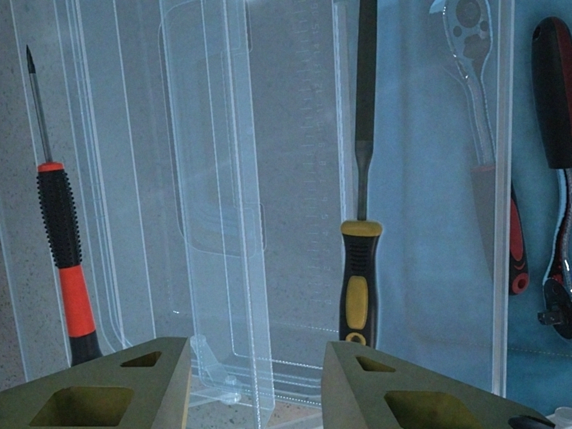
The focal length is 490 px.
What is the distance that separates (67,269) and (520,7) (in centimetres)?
24.2

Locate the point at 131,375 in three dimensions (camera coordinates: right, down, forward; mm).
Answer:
(-23, 24, 73)

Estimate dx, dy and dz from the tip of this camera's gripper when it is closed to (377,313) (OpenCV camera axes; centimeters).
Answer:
(4.4, 1.3, 10.7)

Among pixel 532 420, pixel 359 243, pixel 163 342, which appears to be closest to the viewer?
pixel 532 420

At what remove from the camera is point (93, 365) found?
0.07 meters

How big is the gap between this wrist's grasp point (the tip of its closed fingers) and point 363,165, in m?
0.12

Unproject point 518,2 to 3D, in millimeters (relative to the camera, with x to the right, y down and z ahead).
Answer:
(110, -101, 231)

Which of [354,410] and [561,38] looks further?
[561,38]

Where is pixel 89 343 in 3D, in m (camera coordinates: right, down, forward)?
(-0.089, 0.058, 0.220)

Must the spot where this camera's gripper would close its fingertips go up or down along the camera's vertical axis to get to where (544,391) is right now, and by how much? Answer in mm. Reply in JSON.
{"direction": "down", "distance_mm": 55}

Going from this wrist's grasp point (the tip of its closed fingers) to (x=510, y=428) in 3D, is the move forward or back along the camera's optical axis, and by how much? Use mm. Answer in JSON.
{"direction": "back", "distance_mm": 32}

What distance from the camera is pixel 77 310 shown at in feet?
0.71

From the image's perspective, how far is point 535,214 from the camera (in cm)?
24.6

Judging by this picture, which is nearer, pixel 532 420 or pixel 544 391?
pixel 532 420

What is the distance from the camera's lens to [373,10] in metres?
0.18

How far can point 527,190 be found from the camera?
0.806 feet

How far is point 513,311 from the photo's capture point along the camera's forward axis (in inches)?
10.23

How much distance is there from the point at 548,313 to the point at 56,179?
0.760ft

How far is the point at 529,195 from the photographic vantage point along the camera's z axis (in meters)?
0.25

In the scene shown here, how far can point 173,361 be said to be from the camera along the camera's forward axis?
7.8 cm

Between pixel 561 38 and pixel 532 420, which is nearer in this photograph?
pixel 532 420

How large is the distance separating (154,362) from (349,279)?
0.13 meters

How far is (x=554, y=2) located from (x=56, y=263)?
0.26 metres

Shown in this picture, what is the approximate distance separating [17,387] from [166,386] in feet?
0.07

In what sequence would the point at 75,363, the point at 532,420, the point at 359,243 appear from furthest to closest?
the point at 75,363
the point at 359,243
the point at 532,420

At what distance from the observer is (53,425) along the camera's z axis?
0.220 ft
